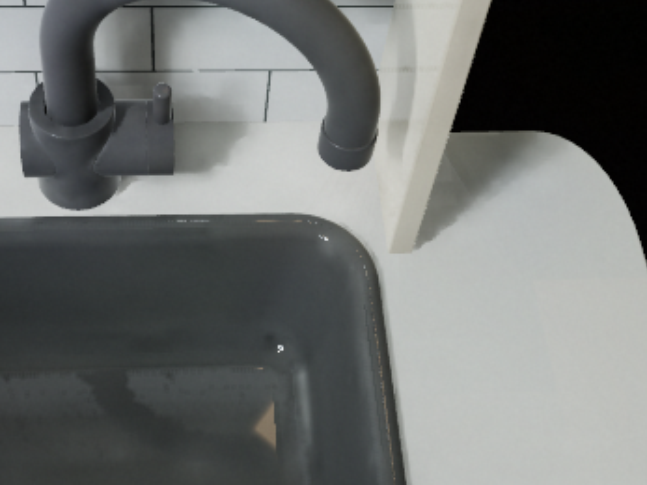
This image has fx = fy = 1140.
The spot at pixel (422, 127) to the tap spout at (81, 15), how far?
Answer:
126mm
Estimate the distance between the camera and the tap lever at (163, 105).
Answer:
442mm
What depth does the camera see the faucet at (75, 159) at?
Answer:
447mm
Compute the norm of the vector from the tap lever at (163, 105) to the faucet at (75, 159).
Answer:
41mm
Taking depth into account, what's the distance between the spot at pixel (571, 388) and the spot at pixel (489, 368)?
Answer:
33mm
